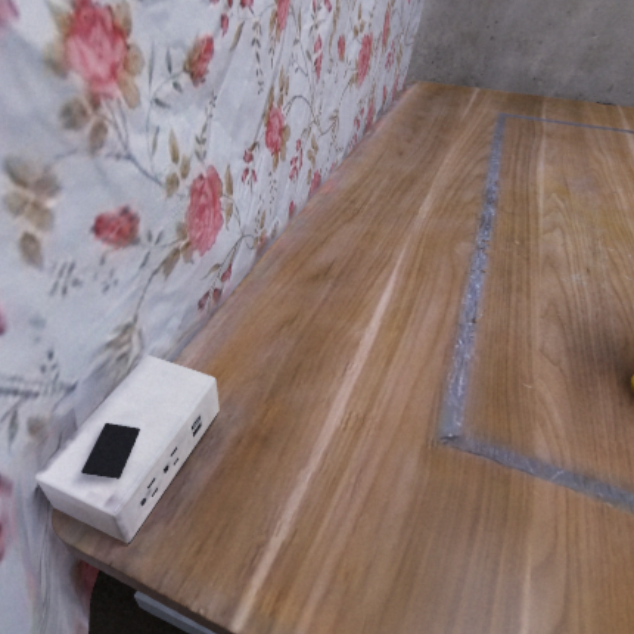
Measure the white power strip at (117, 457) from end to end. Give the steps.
True size ≈ 14.2 cm
Endpoints: (76, 518), (180, 365)
Size in pixels = √((180 − 76)² + (518 − 365)²) = 185 px
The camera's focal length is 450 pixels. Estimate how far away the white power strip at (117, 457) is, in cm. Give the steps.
Distance from the camera = focal length × true size ÷ size in pixels = 450 × 14.2 ÷ 185 = 34.5 cm
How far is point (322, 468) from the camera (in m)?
0.38
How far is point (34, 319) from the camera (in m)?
0.33
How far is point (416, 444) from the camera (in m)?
0.40
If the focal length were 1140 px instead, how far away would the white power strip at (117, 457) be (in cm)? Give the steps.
Distance from the camera = focal length × true size ÷ size in pixels = 1140 × 14.2 ÷ 185 = 87.5 cm
